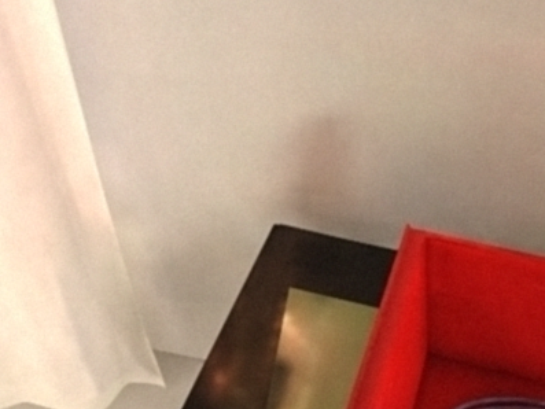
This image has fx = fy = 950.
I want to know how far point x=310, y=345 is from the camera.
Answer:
roughly 74 centimetres
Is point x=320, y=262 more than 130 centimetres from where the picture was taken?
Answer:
no
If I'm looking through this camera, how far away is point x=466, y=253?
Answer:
roughly 63 centimetres
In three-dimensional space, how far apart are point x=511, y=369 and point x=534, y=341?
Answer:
roughly 4 centimetres
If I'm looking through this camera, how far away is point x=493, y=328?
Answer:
roughly 67 centimetres
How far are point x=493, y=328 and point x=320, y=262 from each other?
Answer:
roughly 17 centimetres
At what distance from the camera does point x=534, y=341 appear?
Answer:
roughly 67 centimetres
